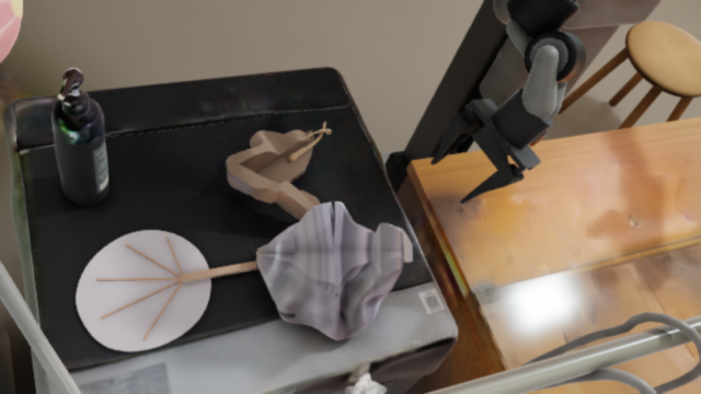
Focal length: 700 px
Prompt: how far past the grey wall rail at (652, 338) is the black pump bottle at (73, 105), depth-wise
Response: 35.4 cm

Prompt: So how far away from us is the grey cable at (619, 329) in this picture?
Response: 50.7 cm

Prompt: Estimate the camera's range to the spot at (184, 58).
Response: 228.0 cm

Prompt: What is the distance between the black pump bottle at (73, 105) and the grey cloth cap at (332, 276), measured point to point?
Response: 37.7 cm

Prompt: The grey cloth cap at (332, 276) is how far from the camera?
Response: 88.9 cm

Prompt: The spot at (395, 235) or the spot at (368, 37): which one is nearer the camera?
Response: the spot at (395, 235)

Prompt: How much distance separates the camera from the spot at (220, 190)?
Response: 104.4 cm

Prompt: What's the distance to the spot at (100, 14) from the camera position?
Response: 229.0 cm

